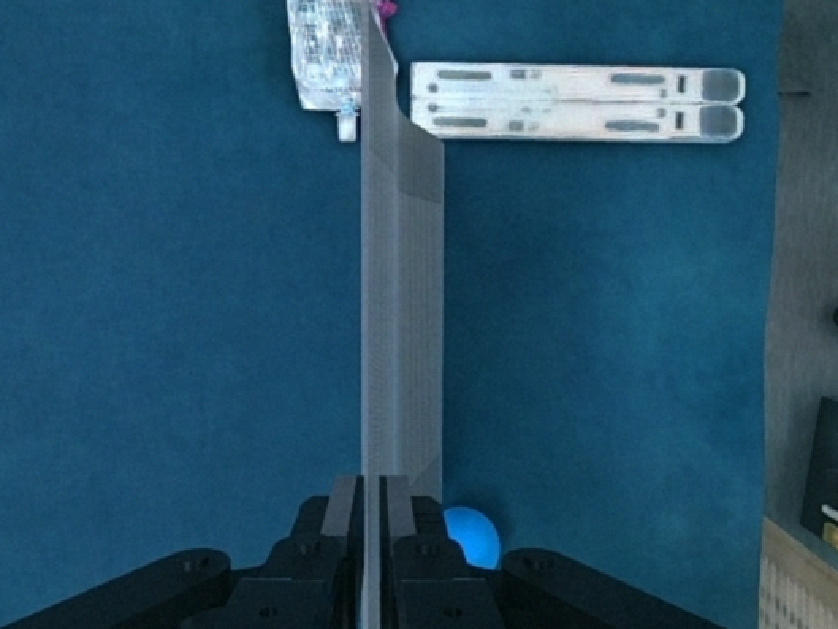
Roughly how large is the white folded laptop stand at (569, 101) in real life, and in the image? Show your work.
Physical size ≈ 26.9 cm
Endpoints: (411, 99), (733, 105)
Size in the image = √((733 - 411)² + (105 - 99)²) = 322 px
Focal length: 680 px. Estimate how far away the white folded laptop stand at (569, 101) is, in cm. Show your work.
Depth = focal length · physical size / size in the image = 680 · 26.9 / 322 = 56.8 cm
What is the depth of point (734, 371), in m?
0.602
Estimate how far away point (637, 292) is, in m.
0.598
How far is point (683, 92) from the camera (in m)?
0.571
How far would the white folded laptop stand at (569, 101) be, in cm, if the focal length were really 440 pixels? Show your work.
Depth = focal length · physical size / size in the image = 440 · 26.9 / 322 = 36.8 cm
